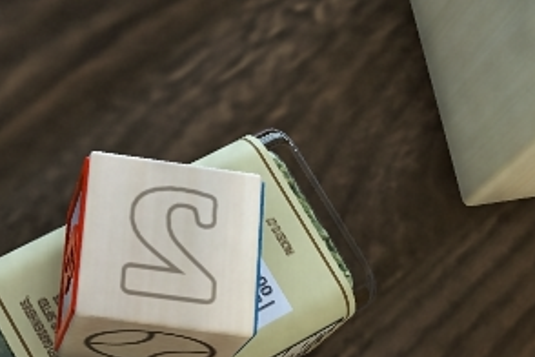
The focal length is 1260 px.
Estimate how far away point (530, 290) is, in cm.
30.1
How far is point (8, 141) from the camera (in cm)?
28.9
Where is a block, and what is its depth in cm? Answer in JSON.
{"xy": [126, 255], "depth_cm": 20.9}
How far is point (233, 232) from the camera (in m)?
0.214
